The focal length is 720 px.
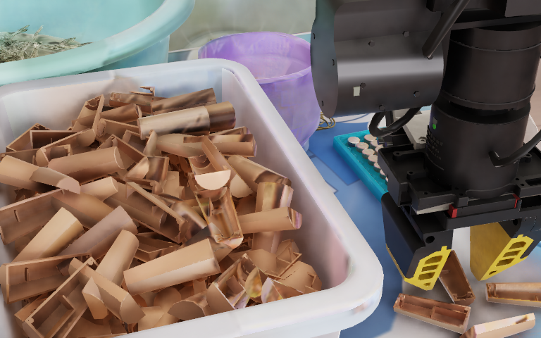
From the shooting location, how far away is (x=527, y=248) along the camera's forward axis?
1.573 ft

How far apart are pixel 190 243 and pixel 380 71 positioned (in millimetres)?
137

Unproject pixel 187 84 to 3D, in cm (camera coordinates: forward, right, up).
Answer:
(56.5, -6.5, 6.6)

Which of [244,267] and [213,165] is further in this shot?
[213,165]

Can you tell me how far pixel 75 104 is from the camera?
545mm

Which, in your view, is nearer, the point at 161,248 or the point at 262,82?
the point at 161,248

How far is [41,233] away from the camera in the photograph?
15.39 inches

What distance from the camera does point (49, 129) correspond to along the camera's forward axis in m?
0.53

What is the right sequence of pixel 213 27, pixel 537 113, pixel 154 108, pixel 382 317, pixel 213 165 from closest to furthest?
pixel 213 165
pixel 382 317
pixel 154 108
pixel 213 27
pixel 537 113

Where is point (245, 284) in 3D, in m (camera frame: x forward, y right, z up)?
(0.388, -0.013, -0.062)

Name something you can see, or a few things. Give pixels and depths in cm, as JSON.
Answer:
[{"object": "brown hollow half cylinder", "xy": [227, 214], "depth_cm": 42.4}]

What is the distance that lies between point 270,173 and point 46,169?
13.9 centimetres

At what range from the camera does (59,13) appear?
0.85 m

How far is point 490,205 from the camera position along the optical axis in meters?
0.43

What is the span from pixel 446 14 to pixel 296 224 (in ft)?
0.47

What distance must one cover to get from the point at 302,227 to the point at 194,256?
8.9 centimetres

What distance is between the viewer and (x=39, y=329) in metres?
0.35

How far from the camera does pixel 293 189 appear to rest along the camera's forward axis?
44.5 centimetres
